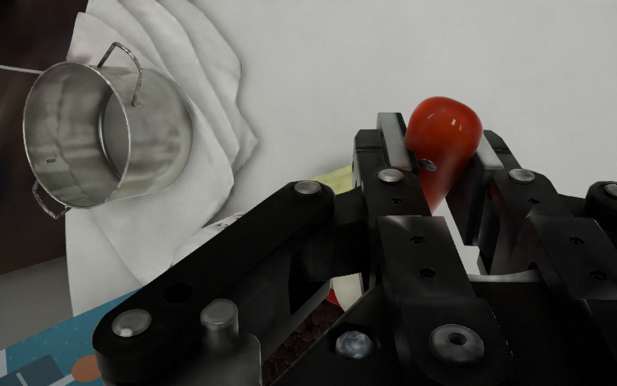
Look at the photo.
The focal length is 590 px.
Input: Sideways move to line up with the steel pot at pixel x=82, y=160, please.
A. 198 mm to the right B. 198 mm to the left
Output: B.
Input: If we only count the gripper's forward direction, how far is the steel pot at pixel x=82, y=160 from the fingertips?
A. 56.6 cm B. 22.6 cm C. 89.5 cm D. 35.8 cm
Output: B.
